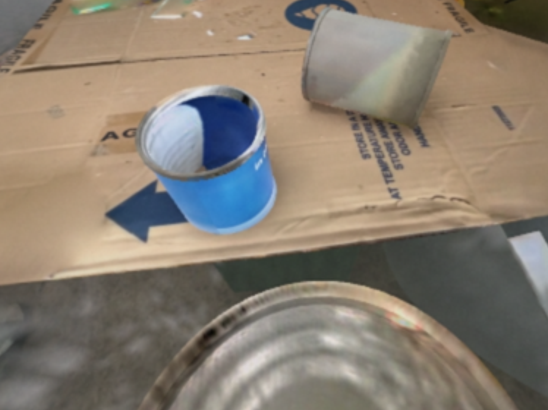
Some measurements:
[request] In this picture, how far from the camera is point <57, 210>?
[reply] 21.2 centimeters
[request] Give me the range from the camera to the bare grey can at pixel <406, 65>.
[reply] 18.7 centimeters
[request] Which one is deeper in the image, point <94, 224> or the open blue can at pixel <238, 161>?
[reply] point <94, 224>
[request] For the log: distance between the open blue can at pixel <238, 161> and the bare grey can at pixel <406, 65>?
[reply] 14.0 centimeters
[request] Under 37 centimeters from the camera, point <529, 211>? Return a boolean.
[reply] true
[request] In terms of distance from the camera, does point <91, 245> exceed point <115, 94>? Return a boolean.
[reply] false
[request] what is distance of point <205, 145> to the camera
[reply] 21.1 centimeters
